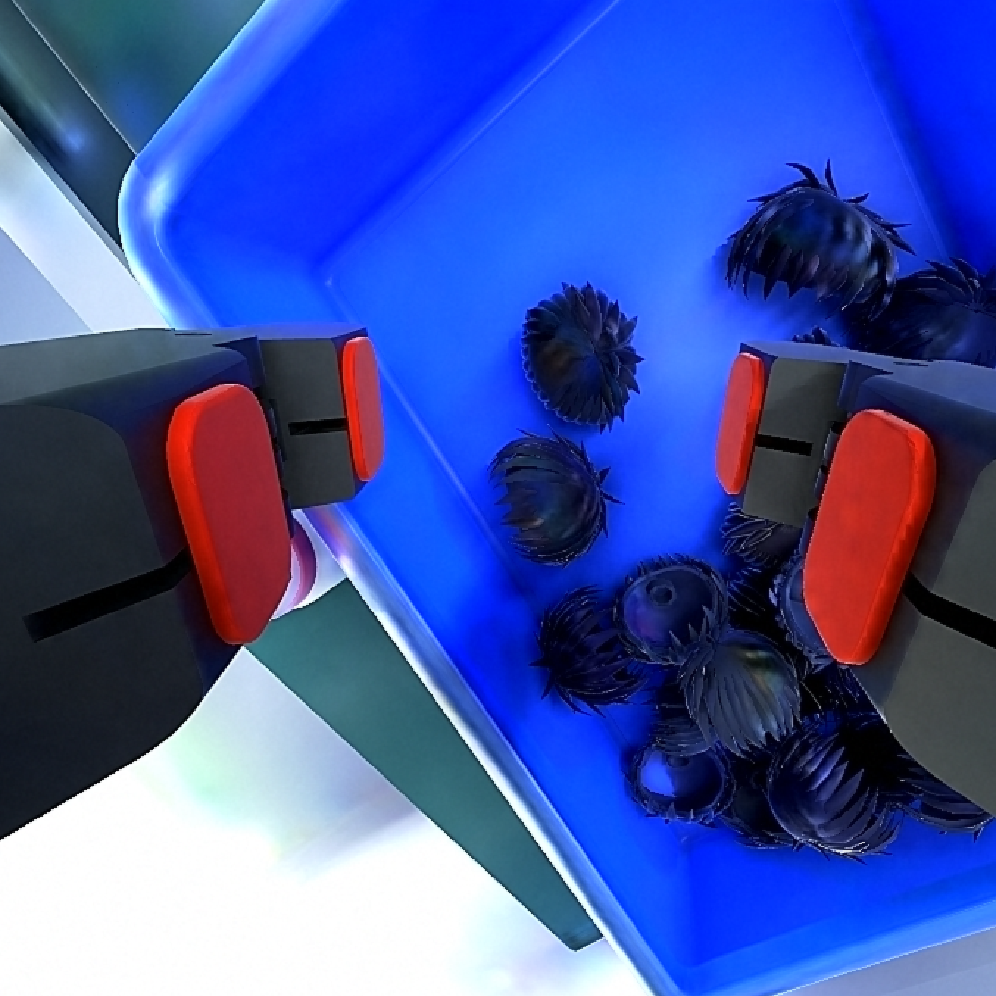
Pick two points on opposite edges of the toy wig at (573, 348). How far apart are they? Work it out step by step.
Physical span ≈ 5.3 cm
Opposite edges: (526, 321), (638, 386)
Apparent span = √((638 - 526)² + (386 - 321)²) = 129 px
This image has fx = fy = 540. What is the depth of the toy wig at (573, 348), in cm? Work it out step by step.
Depth = focal length · physical span / apparent span = 540 · 5.3 / 129 = 22.2 cm
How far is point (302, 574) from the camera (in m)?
0.253
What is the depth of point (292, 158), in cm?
18.9
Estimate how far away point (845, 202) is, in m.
0.206
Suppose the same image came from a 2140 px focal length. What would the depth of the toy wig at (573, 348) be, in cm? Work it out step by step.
Depth = focal length · physical span / apparent span = 2140 · 5.3 / 129 = 87.9 cm
